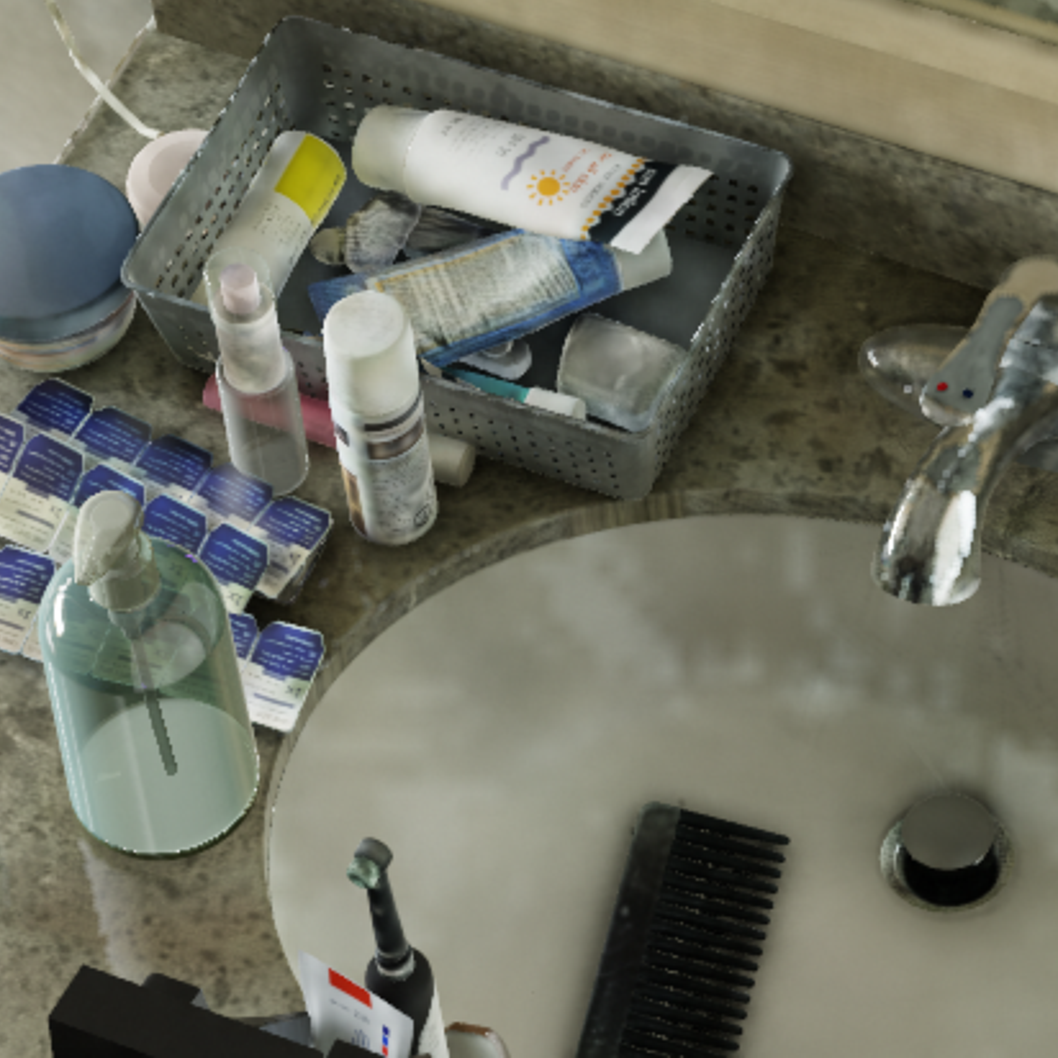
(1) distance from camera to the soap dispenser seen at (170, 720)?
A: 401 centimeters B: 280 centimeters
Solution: B
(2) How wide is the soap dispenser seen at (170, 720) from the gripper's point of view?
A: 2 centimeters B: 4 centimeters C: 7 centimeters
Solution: C
